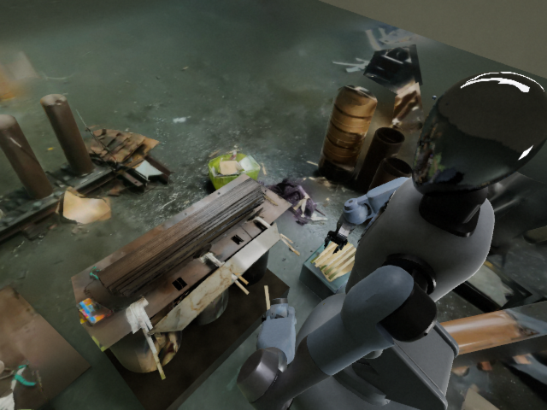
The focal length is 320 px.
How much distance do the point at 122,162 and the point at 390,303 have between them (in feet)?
6.156

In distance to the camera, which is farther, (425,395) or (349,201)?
(349,201)

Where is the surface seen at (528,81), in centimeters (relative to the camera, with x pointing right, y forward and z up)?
(36.8, 46.2, 17.8)

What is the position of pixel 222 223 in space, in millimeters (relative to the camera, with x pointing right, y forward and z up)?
(-178, 1121, -64)

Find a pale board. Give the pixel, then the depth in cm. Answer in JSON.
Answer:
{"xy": [235, 267], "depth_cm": 105.7}

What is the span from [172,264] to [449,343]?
2.996 feet

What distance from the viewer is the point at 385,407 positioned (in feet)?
3.565

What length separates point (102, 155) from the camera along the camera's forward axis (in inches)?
76.99

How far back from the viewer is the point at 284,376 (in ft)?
2.182

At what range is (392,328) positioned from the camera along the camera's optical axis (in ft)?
1.833

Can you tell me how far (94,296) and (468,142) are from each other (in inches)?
41.15

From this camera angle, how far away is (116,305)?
0.968 m

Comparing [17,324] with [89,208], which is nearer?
[17,324]

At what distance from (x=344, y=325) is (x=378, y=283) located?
105 mm

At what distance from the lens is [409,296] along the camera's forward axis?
54.5 cm

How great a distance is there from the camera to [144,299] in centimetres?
98.7

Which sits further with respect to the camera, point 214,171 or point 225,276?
point 214,171

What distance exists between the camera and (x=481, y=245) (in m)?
0.597
